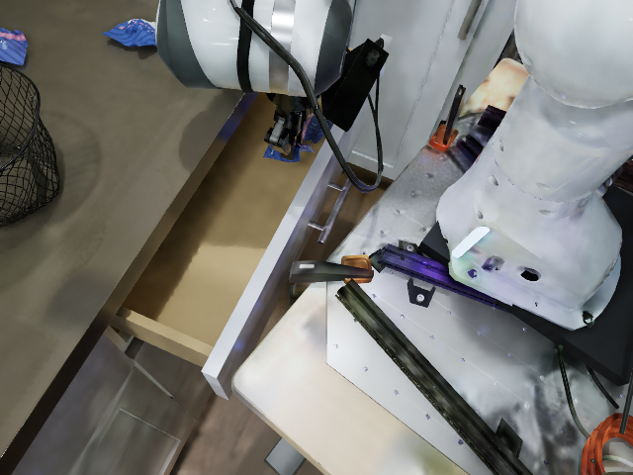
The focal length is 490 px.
The distance separating point (547, 325) and the cabinet door at (129, 435) is roughly 26.9 in.
The scene depth at the cabinet door at (129, 435) is 32.8 in.
The actual distance between point (606, 62) and the black wire basket at (42, 184) is close to 22.8 in.
The black wire basket at (42, 184) has a depth from the camera of 23.0 in.
